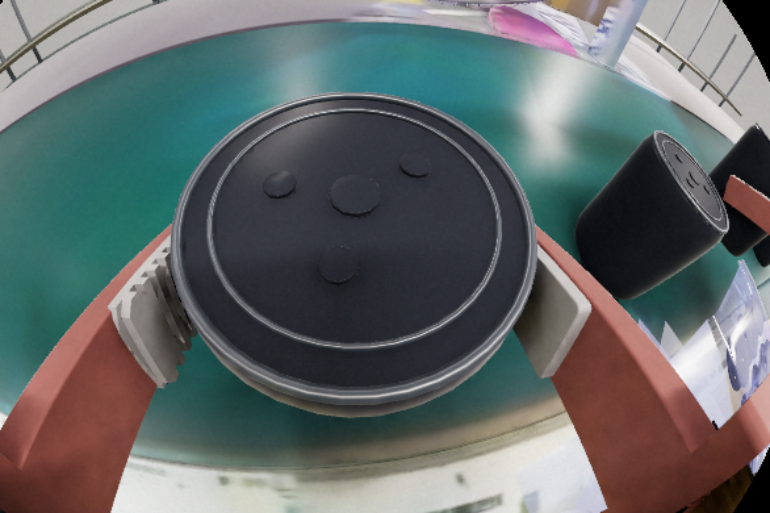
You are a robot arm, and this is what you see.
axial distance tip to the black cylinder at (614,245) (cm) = 3.8
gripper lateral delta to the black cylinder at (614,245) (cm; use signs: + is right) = +14.0
